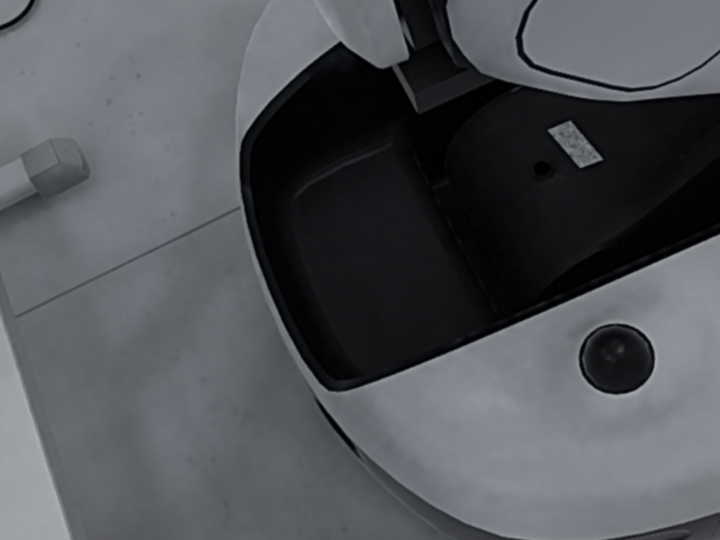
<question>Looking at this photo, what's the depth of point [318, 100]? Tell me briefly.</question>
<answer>Roughly 91.0 cm from the viewpoint.</answer>
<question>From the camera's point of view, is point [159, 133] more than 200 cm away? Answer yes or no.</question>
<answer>no</answer>
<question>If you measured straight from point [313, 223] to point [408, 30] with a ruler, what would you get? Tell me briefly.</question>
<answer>Best guess: 41.3 cm.</answer>
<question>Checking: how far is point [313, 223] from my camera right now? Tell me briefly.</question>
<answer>Close to 95.2 cm.</answer>
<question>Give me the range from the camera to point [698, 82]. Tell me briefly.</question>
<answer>61.3 cm.</answer>
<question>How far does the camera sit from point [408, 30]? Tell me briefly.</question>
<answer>About 55.3 cm from the camera.</answer>
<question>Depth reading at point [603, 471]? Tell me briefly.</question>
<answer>That's 71.0 cm.</answer>
